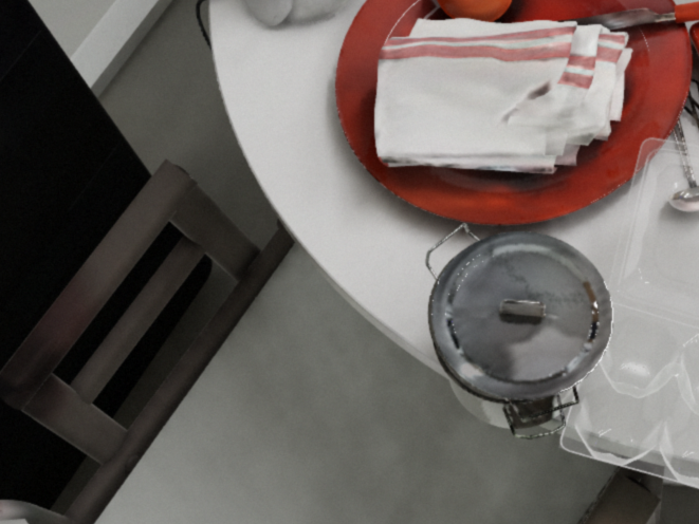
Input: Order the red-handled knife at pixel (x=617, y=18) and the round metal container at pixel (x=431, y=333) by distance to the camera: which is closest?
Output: The round metal container
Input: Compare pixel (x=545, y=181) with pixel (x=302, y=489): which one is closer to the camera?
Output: Pixel (x=545, y=181)
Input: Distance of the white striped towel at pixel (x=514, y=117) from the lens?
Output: 66.2 centimeters
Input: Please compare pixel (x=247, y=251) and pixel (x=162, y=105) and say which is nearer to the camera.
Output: Pixel (x=247, y=251)
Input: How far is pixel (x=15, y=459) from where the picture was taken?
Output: 131.9 centimeters
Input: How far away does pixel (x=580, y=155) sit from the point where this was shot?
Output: 71.1 centimeters
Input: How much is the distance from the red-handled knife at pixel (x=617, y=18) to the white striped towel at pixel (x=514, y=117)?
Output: 14.2 centimeters
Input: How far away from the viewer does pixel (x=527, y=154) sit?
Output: 66.6 centimeters
